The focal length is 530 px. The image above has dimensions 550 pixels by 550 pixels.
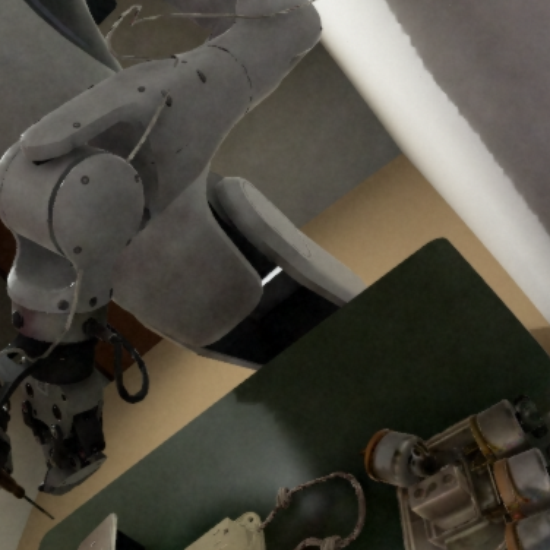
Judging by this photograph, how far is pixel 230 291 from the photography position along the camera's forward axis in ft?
2.21

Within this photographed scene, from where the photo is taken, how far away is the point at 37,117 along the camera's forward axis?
54.6 cm

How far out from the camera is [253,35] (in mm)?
475

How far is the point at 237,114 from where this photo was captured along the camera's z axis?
45.8 cm

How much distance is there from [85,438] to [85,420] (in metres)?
0.01

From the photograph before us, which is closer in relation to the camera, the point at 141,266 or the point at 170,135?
the point at 170,135

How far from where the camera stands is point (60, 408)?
0.37 metres

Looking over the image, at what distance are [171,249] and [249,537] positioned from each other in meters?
0.34

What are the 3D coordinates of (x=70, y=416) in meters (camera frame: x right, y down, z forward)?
(-0.157, 0.102, 0.370)

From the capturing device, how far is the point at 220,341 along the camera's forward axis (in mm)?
870

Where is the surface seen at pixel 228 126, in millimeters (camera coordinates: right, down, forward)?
(-43, -130, 453)

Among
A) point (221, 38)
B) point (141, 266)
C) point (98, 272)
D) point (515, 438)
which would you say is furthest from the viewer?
point (141, 266)

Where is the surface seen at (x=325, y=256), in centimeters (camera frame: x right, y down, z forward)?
(8.8, -3.2, 91.3)

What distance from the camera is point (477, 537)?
26.0 cm

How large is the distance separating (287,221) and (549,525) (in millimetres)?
658

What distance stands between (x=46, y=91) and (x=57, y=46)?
5.2 centimetres

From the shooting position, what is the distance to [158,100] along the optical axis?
361 mm

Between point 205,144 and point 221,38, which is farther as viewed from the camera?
point 221,38

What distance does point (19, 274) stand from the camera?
1.172 ft

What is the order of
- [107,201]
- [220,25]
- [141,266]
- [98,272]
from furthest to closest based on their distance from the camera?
[141,266] → [220,25] → [98,272] → [107,201]

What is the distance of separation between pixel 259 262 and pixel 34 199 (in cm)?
42.3

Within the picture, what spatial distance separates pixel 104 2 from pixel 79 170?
582 mm

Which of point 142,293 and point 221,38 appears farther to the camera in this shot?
point 142,293
